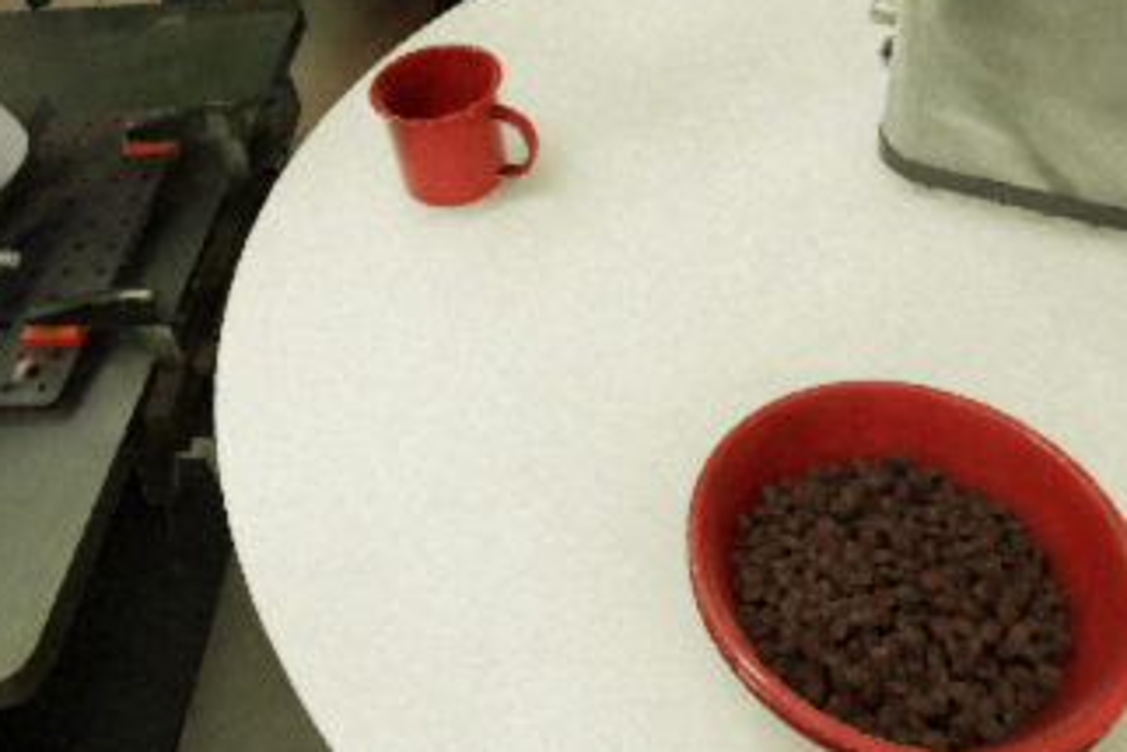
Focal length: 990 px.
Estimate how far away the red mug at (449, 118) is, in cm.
70.5
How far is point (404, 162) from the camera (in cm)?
67.8
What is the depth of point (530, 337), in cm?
59.5
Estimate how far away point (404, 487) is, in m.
0.535
